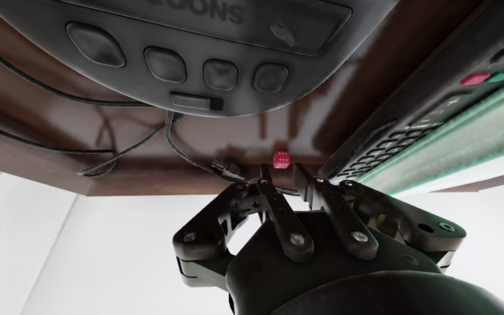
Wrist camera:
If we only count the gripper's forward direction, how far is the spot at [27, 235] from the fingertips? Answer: 2.3cm.
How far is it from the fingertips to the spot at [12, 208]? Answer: 37.0cm.
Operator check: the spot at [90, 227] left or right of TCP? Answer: Left.
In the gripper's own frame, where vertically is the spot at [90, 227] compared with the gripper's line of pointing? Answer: Down: 9.4cm.
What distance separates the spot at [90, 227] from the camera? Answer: 22.3cm.
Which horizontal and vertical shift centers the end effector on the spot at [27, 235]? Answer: Left: 31.9cm, down: 9.7cm.
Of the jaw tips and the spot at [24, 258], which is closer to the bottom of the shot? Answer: The spot at [24, 258].
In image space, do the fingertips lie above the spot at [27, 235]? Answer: Yes.
